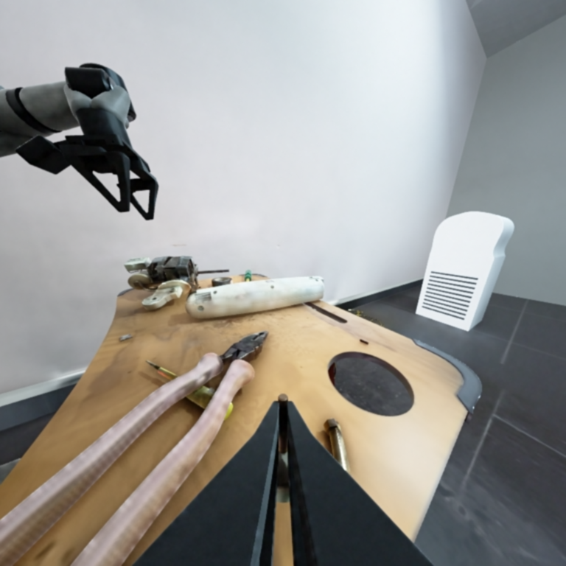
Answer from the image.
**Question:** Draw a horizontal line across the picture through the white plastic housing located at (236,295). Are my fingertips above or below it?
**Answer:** below

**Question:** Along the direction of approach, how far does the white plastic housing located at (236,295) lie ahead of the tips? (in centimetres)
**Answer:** 20.6

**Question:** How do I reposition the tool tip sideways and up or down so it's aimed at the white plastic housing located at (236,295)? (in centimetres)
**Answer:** left by 8.2, up by 3.5

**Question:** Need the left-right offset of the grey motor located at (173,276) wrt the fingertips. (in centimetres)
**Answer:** left by 26.0

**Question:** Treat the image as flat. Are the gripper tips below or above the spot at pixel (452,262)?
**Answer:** below

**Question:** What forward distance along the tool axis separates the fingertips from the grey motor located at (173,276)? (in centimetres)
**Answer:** 30.9

